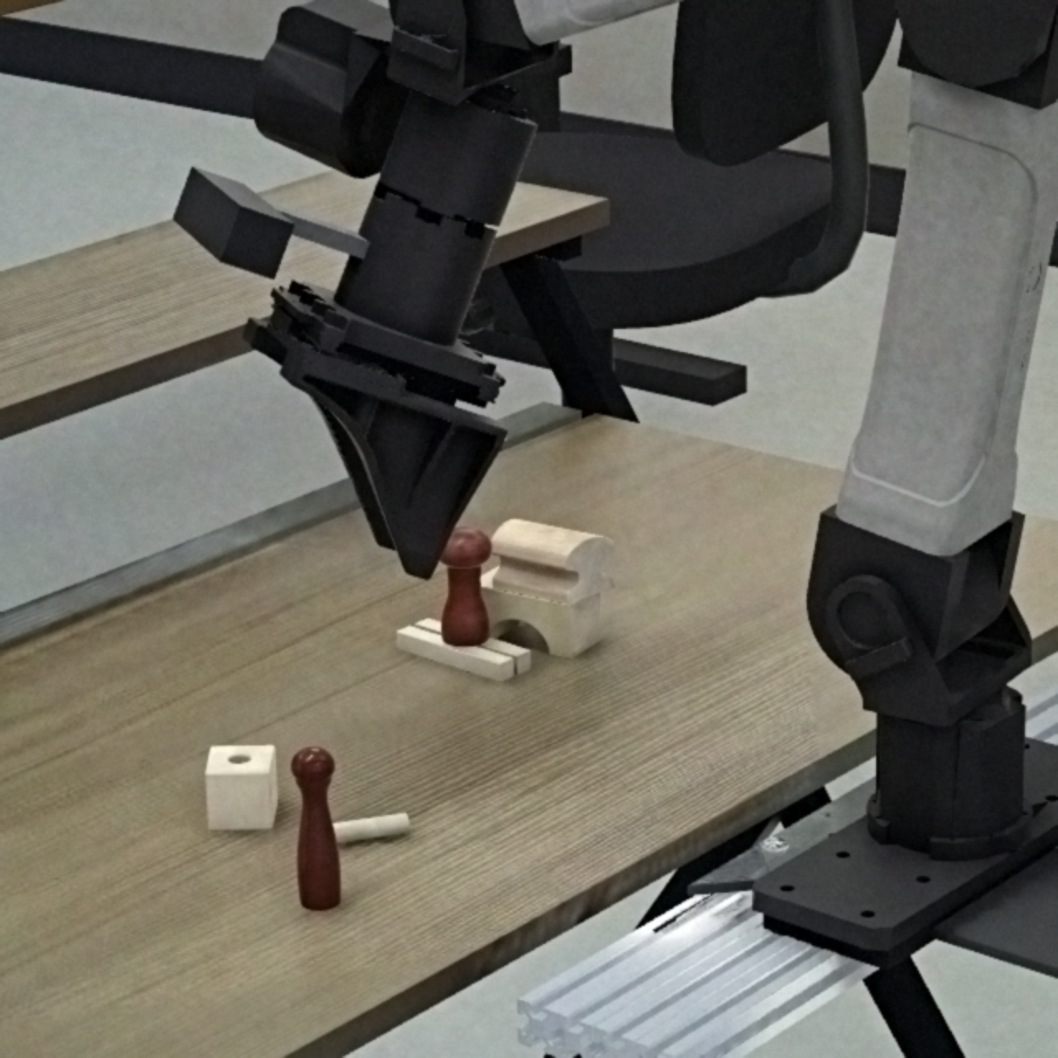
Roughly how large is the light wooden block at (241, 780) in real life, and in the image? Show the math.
Real size ≈ 3.9 cm
Opposite edges: (241, 745), (241, 829)
Apparent size = 829 - 745 = 84 px
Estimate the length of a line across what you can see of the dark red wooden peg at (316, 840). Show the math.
Real size ≈ 7.3 cm
Opposite edges: (312, 745), (320, 910)
Apparent size = √((320 - 312)² + (910 - 745)²) = 165 px
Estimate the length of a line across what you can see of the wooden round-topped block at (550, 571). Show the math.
Real size ≈ 3.7 cm
Opposite edges: (545, 599), (560, 527)
Apparent size = √((560 - 545)² + (599 - 527)²) = 74 px
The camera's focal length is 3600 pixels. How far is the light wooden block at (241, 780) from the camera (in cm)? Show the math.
Depth = focal length × real size / apparent size = 3600 × 3.9 / 84 = 167.1 cm
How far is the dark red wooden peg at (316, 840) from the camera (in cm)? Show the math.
Depth = focal length × real size / apparent size = 3600 × 7.3 / 165 = 159.3 cm
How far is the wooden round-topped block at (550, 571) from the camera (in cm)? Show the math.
Depth = focal length × real size / apparent size = 3600 × 3.7 / 74 = 180.0 cm
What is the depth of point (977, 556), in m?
1.496
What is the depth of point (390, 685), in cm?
175.1
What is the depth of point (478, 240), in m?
1.558
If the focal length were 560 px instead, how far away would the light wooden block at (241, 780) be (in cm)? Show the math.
Depth = focal length × real size / apparent size = 560 × 3.9 / 84 = 26.0 cm
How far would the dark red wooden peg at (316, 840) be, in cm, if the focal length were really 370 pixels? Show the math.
Depth = focal length × real size / apparent size = 370 × 7.3 / 165 = 16.4 cm
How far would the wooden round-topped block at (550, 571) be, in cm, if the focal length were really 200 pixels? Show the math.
Depth = focal length × real size / apparent size = 200 × 3.7 / 74 = 10.0 cm
